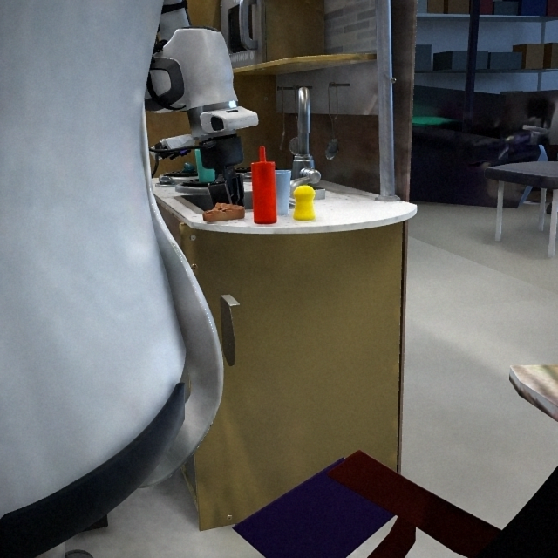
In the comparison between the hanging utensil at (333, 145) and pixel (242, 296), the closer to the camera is pixel (242, 296).
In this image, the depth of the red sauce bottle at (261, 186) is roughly 98.3 centimeters.
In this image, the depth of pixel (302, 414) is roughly 122.4 centimeters.
